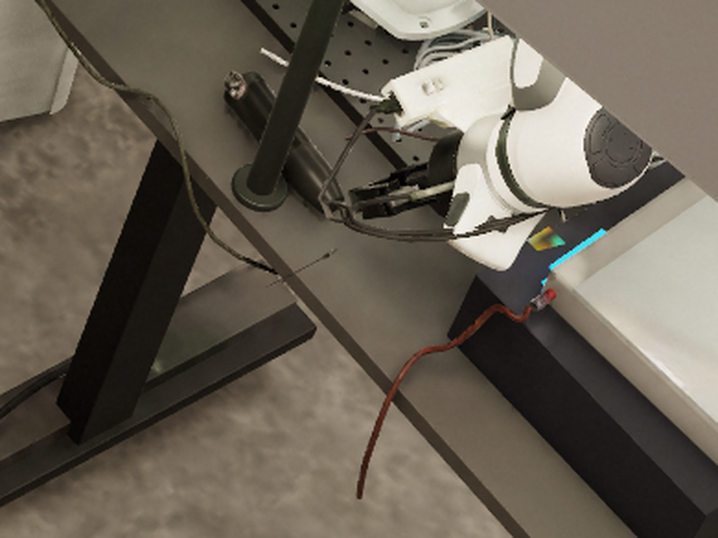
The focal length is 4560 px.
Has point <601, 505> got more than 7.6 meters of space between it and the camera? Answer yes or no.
no

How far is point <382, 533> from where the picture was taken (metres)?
5.13 meters

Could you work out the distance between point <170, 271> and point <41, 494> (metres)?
0.39 meters

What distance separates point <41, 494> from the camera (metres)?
5.03 meters

